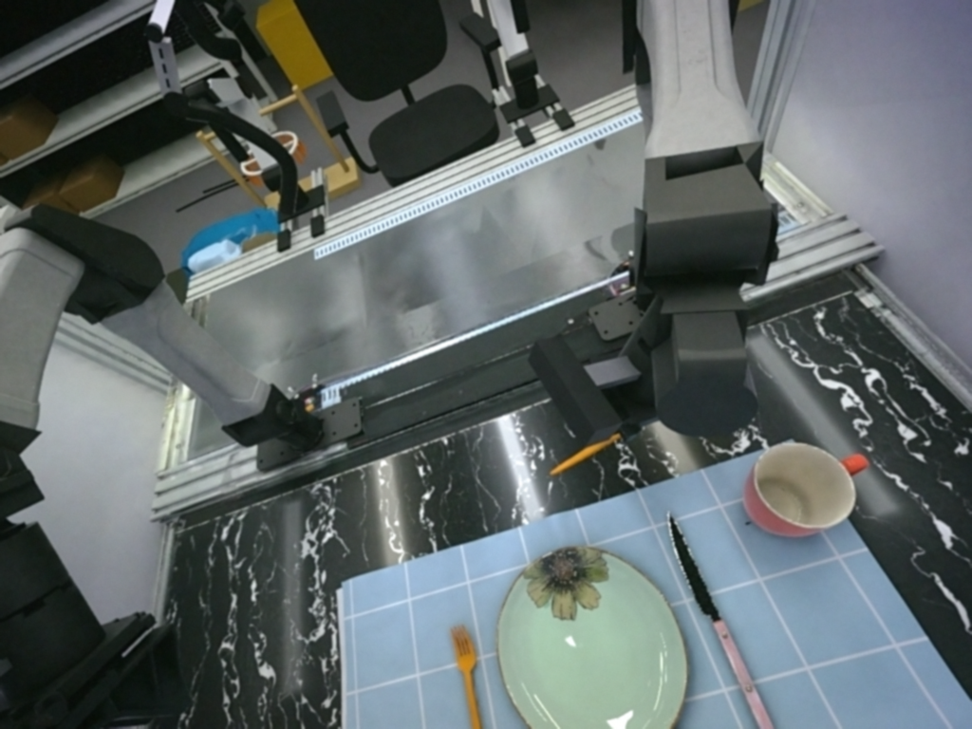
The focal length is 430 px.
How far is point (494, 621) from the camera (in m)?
0.528
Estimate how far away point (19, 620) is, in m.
0.293
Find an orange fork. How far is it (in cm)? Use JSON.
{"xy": [468, 661], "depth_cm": 51.0}
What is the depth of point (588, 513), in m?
0.558
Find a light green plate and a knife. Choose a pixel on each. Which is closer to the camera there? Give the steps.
Light green plate: at (570, 614), depth ≈ 50.1 cm
Knife: at (745, 682), depth ≈ 43.0 cm
Depths: 43.0 < 50.1
Closer: knife
